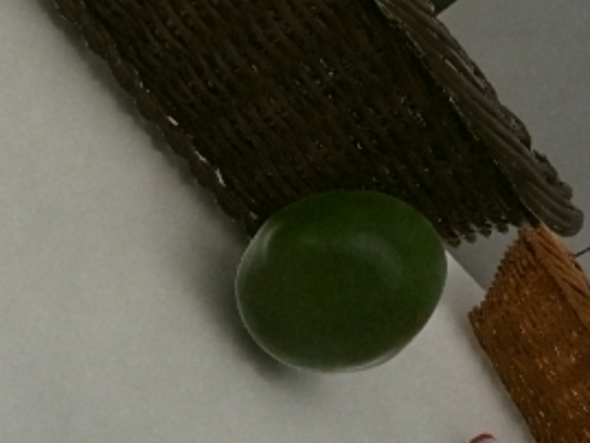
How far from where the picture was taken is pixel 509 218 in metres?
0.336

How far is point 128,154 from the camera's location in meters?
0.311

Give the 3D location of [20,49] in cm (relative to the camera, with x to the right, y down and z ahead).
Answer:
(-8.7, -5.5, 28.4)

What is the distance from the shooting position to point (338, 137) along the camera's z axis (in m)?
0.329

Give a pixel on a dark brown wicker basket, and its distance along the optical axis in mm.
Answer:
(130, 5), 320 mm

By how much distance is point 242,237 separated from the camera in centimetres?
36.1

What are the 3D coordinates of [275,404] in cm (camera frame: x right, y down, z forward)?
(-0.7, 5.7, 29.8)

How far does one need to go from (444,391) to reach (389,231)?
22.1cm

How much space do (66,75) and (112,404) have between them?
0.429 ft

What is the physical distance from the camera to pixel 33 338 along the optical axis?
0.670 feet

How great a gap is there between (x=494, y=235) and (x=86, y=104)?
51.5cm

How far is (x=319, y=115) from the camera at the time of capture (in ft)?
1.074

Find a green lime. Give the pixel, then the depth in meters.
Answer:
(378, 251), 0.279 meters

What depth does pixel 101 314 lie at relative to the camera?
0.236 metres

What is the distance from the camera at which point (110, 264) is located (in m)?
0.256
